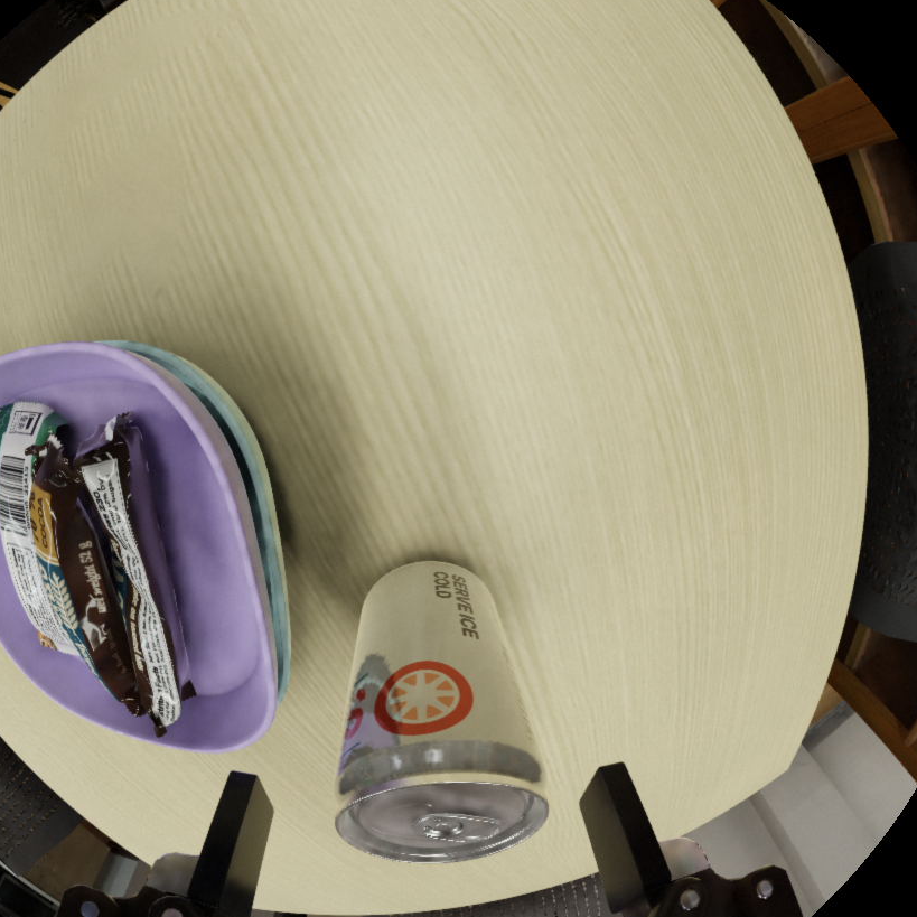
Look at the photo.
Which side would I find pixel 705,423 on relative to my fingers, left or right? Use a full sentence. With the gripper as reference, pixel 705,423 sits to the right.
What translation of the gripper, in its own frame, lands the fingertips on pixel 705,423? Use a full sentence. Shift 13.0 cm to the right, 8.0 cm up and 8.7 cm forward.
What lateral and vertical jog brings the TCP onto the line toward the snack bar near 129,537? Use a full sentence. In its own frame, the gripper should go toward the snack bar near 129,537 by 9.6 cm to the left and 5.1 cm up.
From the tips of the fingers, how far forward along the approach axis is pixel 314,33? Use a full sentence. In the gripper's forward direction, the gap from the tips to pixel 314,33 measures 9.0 cm.
